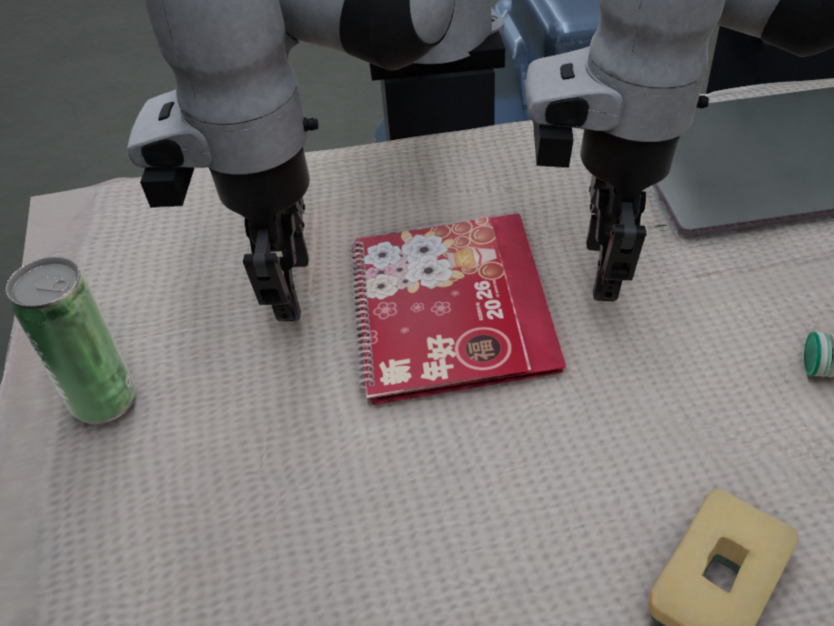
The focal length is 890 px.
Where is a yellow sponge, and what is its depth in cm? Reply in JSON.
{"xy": [673, 591], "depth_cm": 60.6}
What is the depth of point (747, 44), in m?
1.216
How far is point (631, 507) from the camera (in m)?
0.692
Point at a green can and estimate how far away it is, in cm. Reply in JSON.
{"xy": [54, 291], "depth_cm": 65.6}
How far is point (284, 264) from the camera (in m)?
0.746
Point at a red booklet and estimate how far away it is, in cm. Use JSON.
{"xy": [487, 288], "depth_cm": 83.3}
